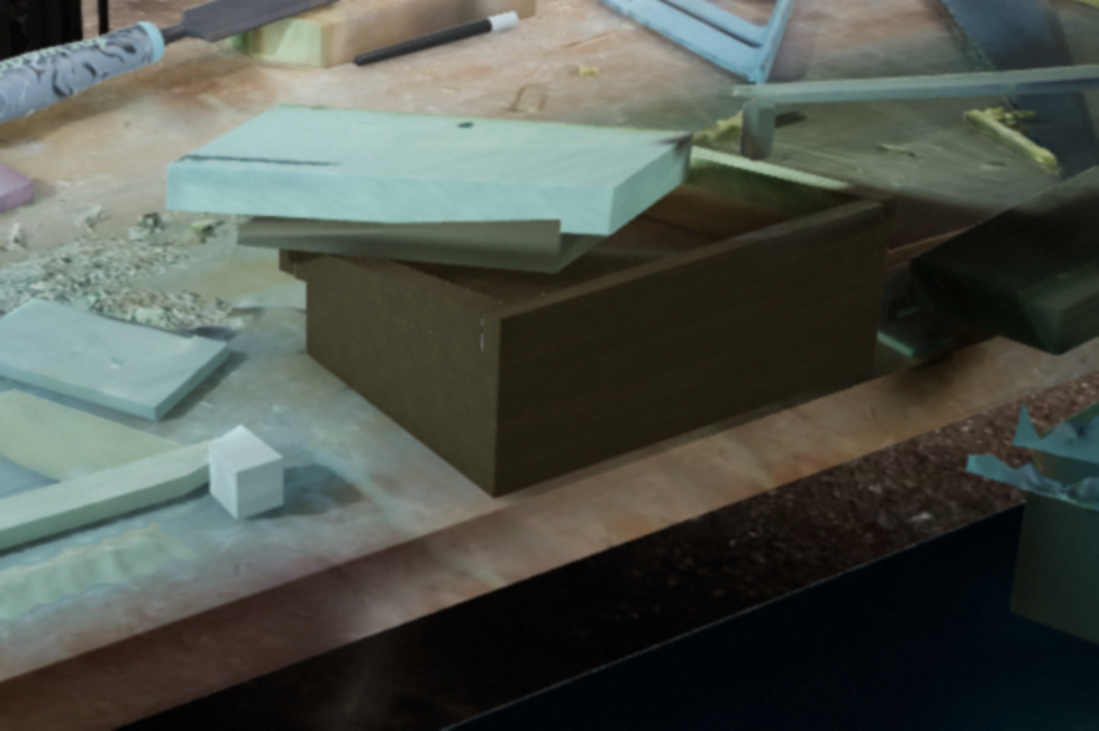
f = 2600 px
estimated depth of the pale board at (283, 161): 1.24 metres
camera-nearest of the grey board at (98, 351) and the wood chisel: The grey board
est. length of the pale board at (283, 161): 0.23 metres
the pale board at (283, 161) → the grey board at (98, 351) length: 0.13 metres
